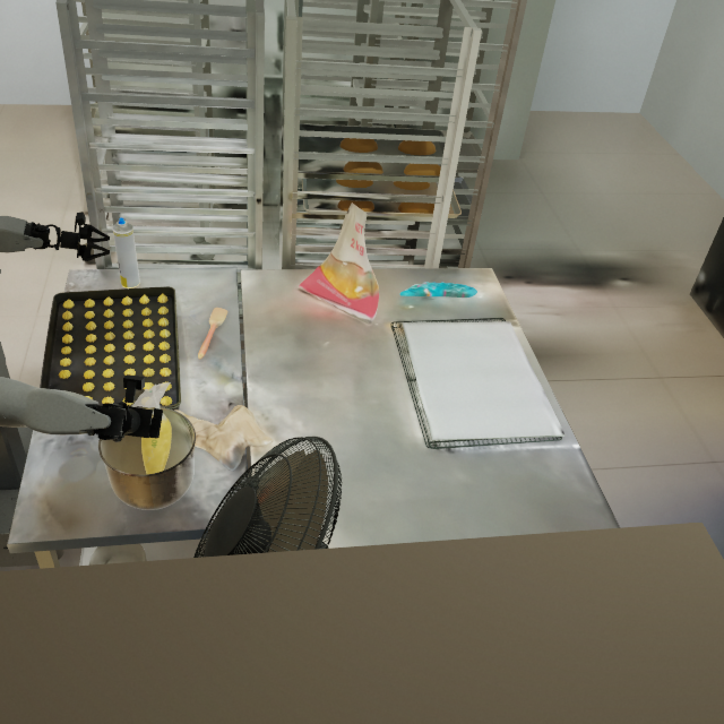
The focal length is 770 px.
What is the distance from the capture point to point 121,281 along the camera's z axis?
269.4 cm

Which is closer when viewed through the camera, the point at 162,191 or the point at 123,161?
the point at 162,191

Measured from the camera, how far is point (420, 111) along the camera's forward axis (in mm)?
3021

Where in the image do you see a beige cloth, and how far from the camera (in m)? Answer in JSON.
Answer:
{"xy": [246, 431], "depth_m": 2.191}

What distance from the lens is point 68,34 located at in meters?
2.259

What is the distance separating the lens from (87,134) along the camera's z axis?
248.6 cm

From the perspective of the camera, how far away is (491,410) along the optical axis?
2.351m

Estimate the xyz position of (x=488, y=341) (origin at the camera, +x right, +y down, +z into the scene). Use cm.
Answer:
(42.8, -7.1, 260.6)

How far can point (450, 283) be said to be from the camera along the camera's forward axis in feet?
9.312

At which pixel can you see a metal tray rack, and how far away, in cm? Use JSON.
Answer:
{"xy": [117, 208], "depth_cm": 267.1}

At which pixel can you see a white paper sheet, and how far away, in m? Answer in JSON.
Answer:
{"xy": [456, 377], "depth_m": 2.454}

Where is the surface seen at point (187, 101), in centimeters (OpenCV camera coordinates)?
(-55.9, -83.4, 245.5)

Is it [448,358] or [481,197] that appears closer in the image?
[448,358]

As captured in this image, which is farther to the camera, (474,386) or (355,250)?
(355,250)

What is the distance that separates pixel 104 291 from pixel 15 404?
3.605 ft

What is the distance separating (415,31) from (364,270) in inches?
36.51

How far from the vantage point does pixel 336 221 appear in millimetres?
3281

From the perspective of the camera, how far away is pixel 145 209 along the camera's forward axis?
2687 mm

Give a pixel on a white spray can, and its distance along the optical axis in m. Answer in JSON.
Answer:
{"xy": [122, 248], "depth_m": 2.593}

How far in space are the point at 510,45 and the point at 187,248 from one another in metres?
1.520

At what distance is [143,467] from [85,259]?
869 mm
